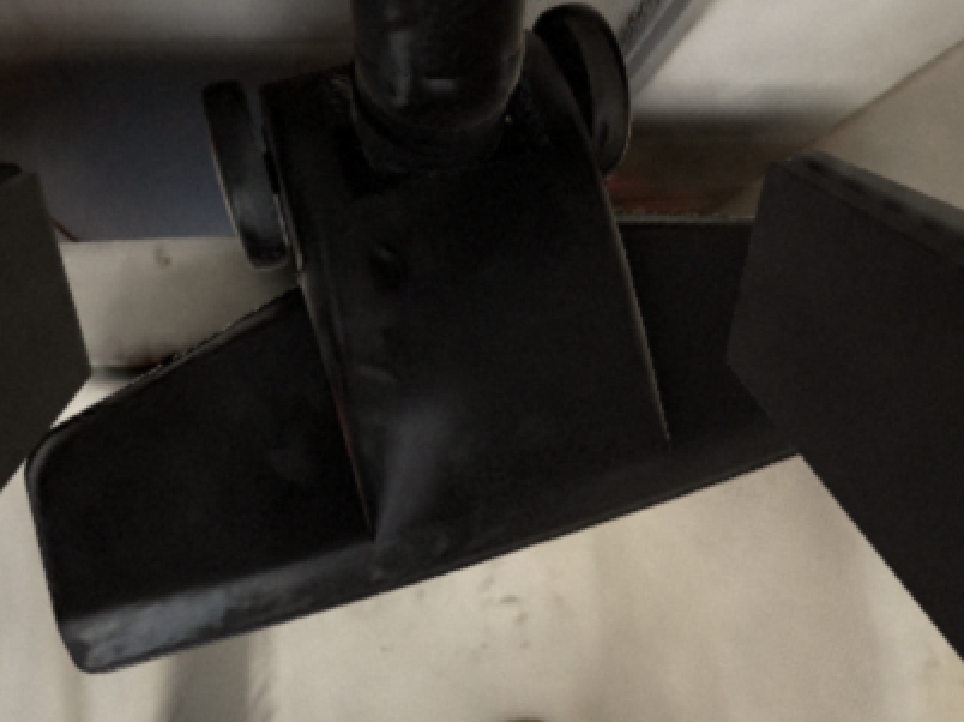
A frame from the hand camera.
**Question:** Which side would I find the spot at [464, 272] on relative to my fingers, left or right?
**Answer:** right

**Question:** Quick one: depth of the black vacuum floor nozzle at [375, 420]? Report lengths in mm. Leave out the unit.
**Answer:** 183

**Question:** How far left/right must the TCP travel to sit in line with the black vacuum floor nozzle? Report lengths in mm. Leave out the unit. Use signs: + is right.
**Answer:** -10

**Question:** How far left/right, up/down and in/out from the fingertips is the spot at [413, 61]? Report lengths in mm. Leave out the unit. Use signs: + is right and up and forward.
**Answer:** (+1, +18, +72)

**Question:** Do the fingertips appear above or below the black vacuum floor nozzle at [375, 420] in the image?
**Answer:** above

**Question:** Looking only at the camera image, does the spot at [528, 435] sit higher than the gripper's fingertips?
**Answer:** no

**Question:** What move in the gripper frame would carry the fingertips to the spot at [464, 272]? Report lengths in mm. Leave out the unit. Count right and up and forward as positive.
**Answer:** (+13, -32, +78)

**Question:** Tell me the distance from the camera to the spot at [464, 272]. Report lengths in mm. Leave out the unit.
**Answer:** 178

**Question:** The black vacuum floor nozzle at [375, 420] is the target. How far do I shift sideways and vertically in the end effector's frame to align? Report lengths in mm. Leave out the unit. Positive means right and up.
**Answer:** (-10, -66)

